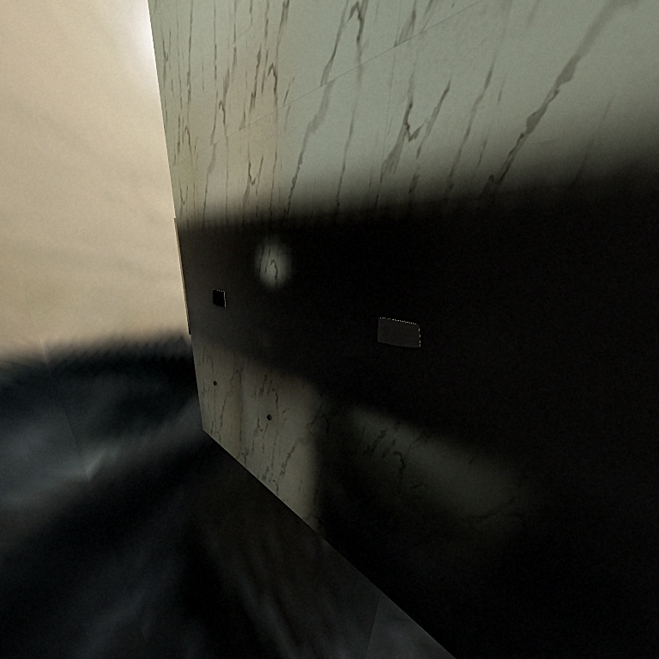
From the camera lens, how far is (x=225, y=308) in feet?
3.549

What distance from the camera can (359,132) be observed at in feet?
1.779

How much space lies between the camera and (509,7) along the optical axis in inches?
14.29

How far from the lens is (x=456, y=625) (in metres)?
0.674

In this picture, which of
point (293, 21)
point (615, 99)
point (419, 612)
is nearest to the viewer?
point (615, 99)

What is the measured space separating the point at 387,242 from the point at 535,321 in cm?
39.6

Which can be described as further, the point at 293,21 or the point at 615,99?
the point at 293,21

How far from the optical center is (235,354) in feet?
3.660

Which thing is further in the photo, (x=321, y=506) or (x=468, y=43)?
(x=321, y=506)

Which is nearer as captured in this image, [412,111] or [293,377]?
[412,111]

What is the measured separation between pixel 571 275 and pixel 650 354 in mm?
190

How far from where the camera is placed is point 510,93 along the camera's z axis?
0.381m

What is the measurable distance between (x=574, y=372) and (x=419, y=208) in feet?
1.667

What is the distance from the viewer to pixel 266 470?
1.176 meters

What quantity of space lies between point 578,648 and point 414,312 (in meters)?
0.962

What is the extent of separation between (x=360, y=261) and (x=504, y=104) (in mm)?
416

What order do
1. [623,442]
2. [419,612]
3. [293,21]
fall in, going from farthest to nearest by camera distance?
[419,612]
[293,21]
[623,442]

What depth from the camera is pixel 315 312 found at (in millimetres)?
746

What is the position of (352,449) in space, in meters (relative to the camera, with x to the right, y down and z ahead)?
(0.093, 0.487, 0.776)

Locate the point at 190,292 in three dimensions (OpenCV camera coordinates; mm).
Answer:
(-930, -249, 1272)

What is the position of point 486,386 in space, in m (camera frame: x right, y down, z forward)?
(0.408, 0.148, 0.494)

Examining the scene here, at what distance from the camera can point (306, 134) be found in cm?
62.7

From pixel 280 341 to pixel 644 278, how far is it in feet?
3.194
